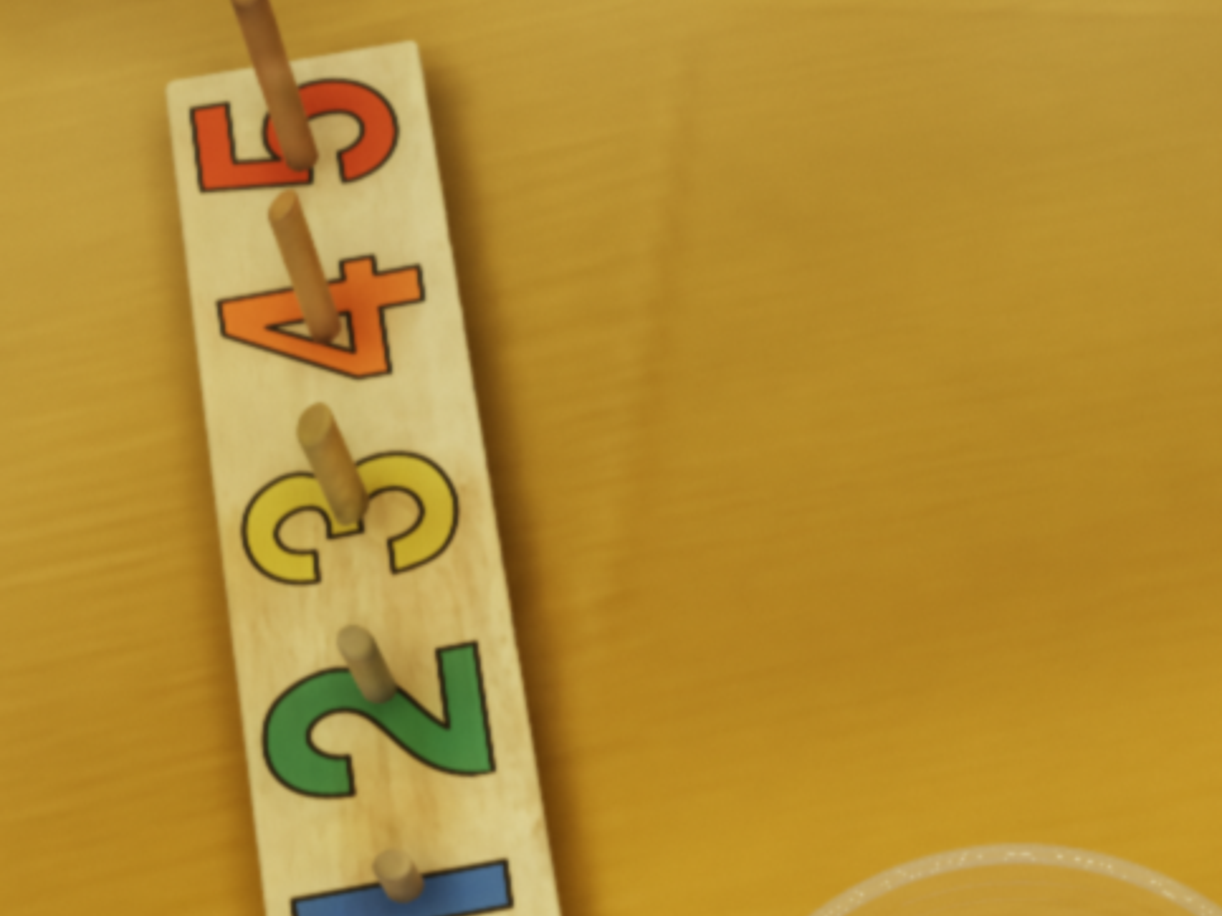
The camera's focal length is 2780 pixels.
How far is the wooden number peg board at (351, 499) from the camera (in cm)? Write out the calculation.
True size ≈ 5.3 cm
Edge pixels: (218, 516), (490, 482)
Apparent size = √((490 − 218)² + (516 − 482)²) = 274 px
Distance = focal length × true size / apparent size = 2780 × 5.3 / 274 = 53.8 cm
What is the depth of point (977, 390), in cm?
56.3
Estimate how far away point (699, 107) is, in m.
0.59
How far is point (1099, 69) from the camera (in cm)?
59.2
